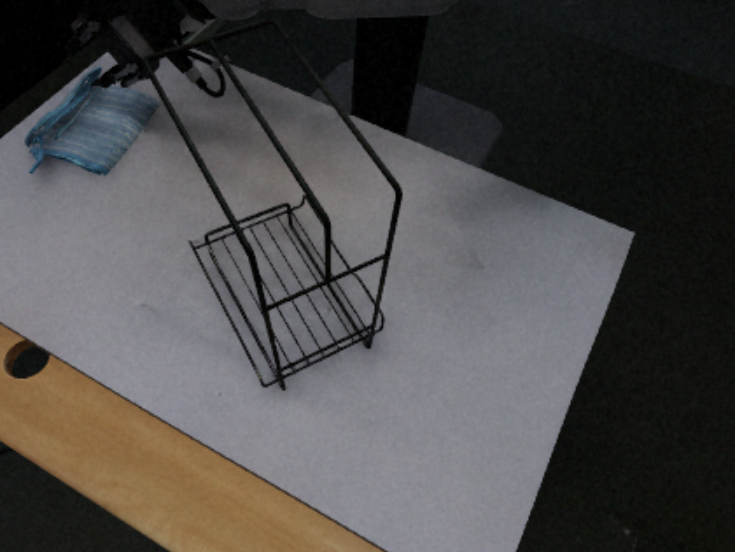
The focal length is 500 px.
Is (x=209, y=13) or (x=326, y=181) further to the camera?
(x=326, y=181)

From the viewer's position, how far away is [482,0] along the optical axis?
2.118 metres

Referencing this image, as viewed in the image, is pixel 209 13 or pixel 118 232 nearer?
pixel 209 13

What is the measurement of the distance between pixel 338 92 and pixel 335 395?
1.022 m

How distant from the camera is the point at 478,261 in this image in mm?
634

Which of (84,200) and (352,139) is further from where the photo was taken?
(352,139)

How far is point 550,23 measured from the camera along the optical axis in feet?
6.773

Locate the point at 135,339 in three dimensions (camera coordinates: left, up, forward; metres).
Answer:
(0.256, -0.070, 0.538)

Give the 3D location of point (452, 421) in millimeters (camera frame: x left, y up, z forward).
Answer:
(-89, -153, 517)

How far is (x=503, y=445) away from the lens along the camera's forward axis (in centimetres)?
50.7

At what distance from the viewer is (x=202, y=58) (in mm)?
525

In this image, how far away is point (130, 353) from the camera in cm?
52.8

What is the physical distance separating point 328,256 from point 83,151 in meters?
0.491

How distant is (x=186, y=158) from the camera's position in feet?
2.268

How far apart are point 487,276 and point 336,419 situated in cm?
25.8

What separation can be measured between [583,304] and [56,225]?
0.647m

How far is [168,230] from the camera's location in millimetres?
623
